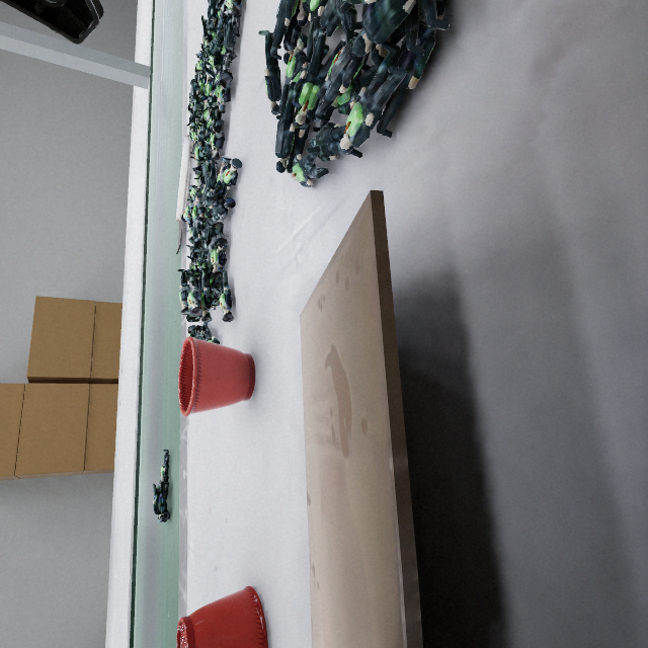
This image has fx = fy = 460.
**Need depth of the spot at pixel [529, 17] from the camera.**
Its depth is about 9.6 centimetres.

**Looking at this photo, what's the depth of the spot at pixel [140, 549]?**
Depth: 61.1 centimetres.

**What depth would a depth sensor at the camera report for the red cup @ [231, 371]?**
The camera is 22.2 centimetres from the red cup @ [231, 371].

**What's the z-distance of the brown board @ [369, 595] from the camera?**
Close to 9.0 centimetres.

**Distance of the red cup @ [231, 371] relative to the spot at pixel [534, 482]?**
That's roughly 15.8 centimetres.

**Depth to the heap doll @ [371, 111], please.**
Maybe 13.0 centimetres.

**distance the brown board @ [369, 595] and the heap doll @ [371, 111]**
I get 11.9 centimetres.

